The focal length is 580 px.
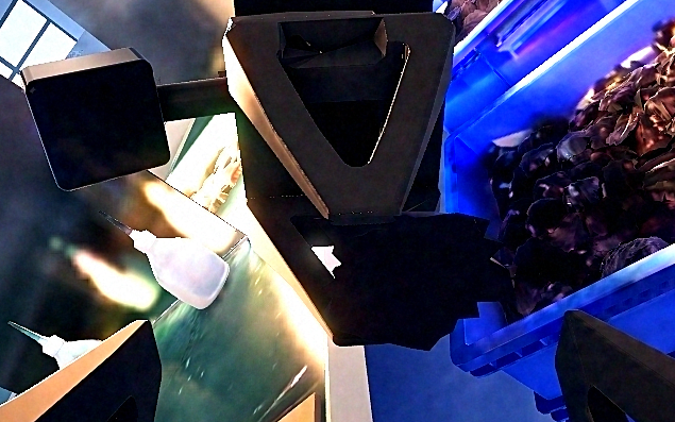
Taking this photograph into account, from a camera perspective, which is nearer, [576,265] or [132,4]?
[576,265]

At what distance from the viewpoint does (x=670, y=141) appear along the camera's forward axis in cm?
61.6

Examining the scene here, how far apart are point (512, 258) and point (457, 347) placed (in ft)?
0.55

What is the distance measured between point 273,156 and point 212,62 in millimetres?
1213

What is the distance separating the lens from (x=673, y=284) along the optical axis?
44.5cm

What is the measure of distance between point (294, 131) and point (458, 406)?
4.111 feet

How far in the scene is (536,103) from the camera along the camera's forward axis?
2.558ft

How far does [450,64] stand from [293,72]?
46 mm

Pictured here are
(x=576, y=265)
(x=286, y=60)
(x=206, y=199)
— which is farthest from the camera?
(x=206, y=199)

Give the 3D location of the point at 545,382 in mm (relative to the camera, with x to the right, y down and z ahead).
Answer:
(202, 166, 561)

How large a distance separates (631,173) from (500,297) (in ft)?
1.78

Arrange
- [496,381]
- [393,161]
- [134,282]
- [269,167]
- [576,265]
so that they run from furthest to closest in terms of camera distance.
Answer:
[496,381] → [576,265] → [134,282] → [269,167] → [393,161]

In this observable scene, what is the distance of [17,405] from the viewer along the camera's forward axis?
75mm

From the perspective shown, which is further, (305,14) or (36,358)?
(36,358)

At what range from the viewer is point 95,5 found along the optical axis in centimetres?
125.9

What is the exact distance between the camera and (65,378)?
8.3 cm

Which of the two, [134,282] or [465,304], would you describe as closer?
[465,304]

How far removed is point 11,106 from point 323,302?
0.38m

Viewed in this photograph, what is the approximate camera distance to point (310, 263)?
16.6 cm

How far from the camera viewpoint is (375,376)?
5.121ft

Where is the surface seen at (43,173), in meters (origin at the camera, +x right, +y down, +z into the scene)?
(-0.236, -0.030, 0.461)

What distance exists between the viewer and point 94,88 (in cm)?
19.5

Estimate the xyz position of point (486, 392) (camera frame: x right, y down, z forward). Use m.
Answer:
(0.320, 0.391, 1.241)
